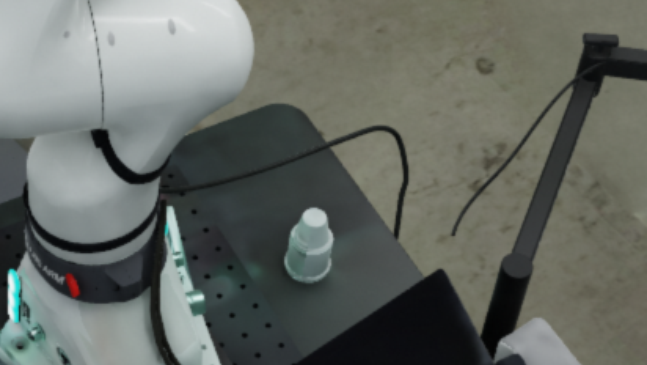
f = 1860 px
Looking at this photo, what's the depth of the white tapered container at [302, 260] (feet)?
5.9

Looking at this photo, what's the depth of the surface at [22, 180] (feet)?
9.4

Looking at this photo, what's the depth of the surface at [376, 302] (feet)?
5.9

Looking at this photo, what's the depth of the surface at [200, 329] (feet)?
5.6

Looking at this photo, what's the depth of the surface at [244, 222] (feet)?
6.1

